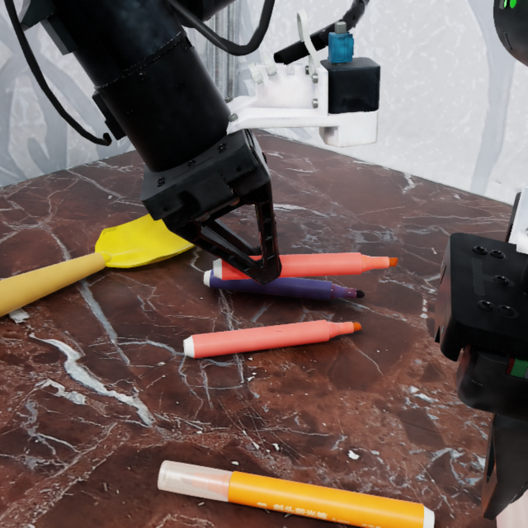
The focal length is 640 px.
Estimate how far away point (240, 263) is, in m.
0.406
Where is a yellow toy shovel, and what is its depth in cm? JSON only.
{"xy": [137, 252], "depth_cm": 54.0}
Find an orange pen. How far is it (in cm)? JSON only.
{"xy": [361, 506], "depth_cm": 30.2}
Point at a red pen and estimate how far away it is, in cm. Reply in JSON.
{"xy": [303, 261], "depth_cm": 41.8}
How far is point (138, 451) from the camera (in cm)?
34.6
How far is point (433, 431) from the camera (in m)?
0.368
